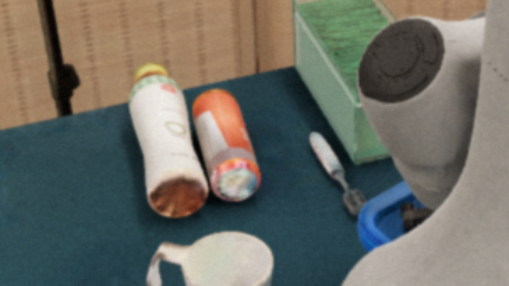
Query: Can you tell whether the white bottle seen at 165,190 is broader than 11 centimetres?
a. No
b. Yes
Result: a
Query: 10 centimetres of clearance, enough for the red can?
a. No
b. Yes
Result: b
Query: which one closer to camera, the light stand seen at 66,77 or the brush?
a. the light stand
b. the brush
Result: b
